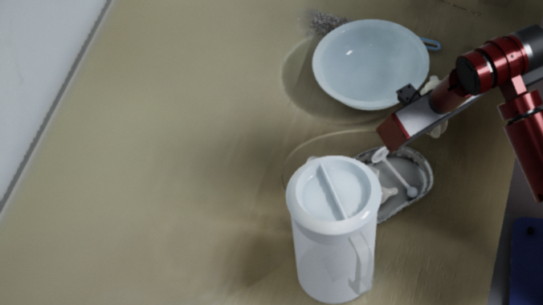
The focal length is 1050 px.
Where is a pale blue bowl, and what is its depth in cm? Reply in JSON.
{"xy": [361, 54], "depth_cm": 189.6}
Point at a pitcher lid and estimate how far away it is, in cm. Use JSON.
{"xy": [321, 182], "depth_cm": 149.7}
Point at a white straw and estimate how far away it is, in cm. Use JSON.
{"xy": [381, 152], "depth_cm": 174.4}
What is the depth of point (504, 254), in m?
2.520
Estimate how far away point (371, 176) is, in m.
1.485
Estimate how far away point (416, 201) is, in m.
1.698
